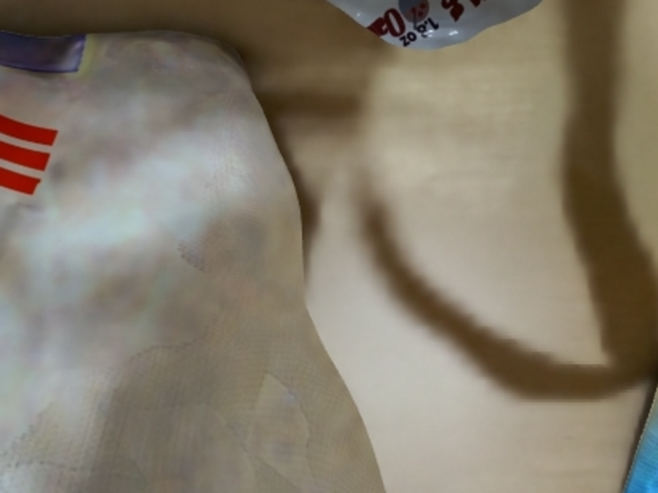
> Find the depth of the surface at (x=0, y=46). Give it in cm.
The camera is 44.8cm from the surface at (x=0, y=46).
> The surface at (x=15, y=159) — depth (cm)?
Depth: 38.5cm.
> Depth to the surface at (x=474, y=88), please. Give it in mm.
Close to 461mm.
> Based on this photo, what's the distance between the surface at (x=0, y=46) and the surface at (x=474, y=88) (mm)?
That's roughly 188mm.
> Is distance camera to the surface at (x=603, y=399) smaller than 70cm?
Yes.
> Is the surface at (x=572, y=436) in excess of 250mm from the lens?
Yes.
